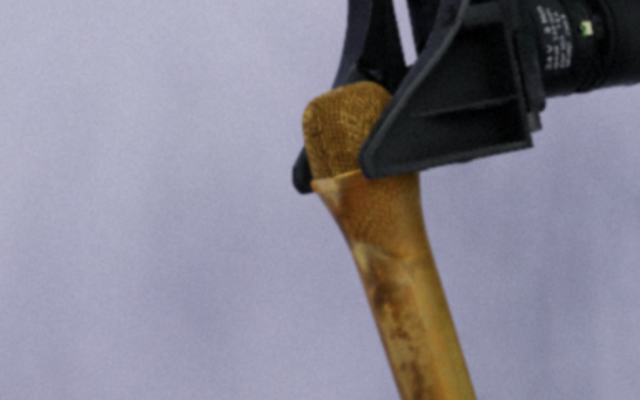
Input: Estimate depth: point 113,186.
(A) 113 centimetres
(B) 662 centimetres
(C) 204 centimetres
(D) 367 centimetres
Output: A
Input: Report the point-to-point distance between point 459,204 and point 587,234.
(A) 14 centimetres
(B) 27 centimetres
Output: A
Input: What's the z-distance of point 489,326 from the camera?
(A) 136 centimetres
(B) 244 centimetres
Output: A
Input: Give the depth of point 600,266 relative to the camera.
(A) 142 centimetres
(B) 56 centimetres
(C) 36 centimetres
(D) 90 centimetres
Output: A
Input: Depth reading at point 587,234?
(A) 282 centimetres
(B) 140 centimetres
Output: B
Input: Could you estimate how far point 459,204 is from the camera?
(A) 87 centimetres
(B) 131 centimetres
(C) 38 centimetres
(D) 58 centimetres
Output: B
